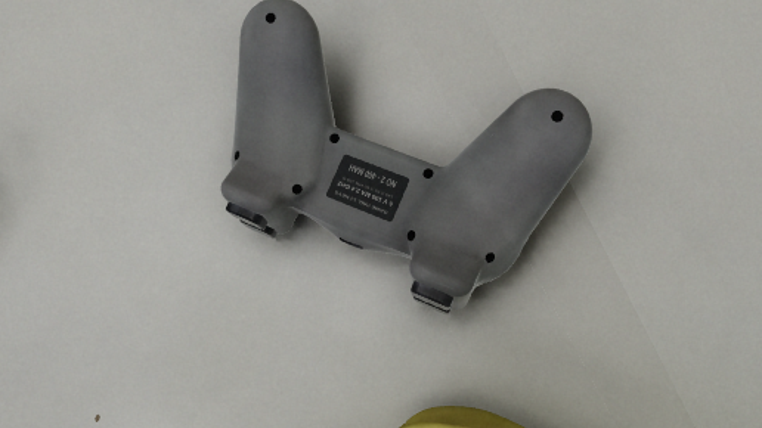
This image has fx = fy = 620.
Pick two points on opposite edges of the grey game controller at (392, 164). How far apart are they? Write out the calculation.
Actual span ~ 13.0 cm
Opposite edges: (235, 112), (543, 215)
Span in the image = sqrt((543 - 235)**2 + (215 - 112)**2) = 325 px
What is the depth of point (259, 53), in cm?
25.0
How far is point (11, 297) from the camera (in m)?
0.287
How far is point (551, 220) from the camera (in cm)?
26.3
